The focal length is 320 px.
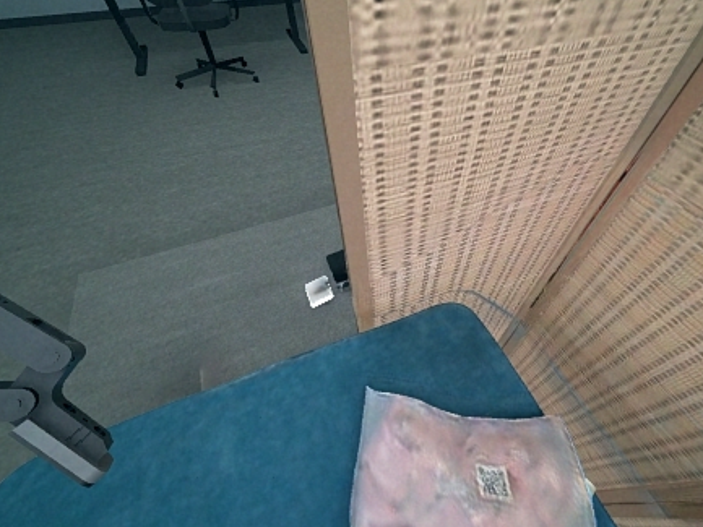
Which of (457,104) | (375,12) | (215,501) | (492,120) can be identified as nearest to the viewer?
(375,12)

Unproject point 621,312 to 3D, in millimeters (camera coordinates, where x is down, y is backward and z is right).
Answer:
(98, -571, 556)

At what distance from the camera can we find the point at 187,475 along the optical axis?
0.450 m

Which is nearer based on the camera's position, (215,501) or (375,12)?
(375,12)

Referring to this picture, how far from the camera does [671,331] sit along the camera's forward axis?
19.24 inches

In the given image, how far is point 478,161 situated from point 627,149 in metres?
0.289

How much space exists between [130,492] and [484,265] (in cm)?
61.0

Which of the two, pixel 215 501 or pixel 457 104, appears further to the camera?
pixel 215 501

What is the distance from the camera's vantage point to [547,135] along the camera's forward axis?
376 mm

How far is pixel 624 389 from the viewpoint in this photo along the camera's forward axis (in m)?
0.624

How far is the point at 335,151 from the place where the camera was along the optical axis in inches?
12.61

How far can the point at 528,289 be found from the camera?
0.745 m

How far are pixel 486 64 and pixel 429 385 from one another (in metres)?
0.418

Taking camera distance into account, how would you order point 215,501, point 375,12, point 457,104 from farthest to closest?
1. point 215,501
2. point 457,104
3. point 375,12

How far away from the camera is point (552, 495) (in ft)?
1.089

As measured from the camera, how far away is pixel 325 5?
0.751ft

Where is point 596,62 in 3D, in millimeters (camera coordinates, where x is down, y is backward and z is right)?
(-228, -313, 280)

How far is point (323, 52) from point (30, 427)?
272 millimetres

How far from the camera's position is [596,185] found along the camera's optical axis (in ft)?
1.625

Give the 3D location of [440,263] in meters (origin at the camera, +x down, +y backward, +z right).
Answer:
(-0.002, -0.532, 0.163)

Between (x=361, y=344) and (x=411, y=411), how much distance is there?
0.133 m

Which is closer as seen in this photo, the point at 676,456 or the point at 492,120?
the point at 492,120

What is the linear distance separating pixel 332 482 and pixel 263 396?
15.1 cm
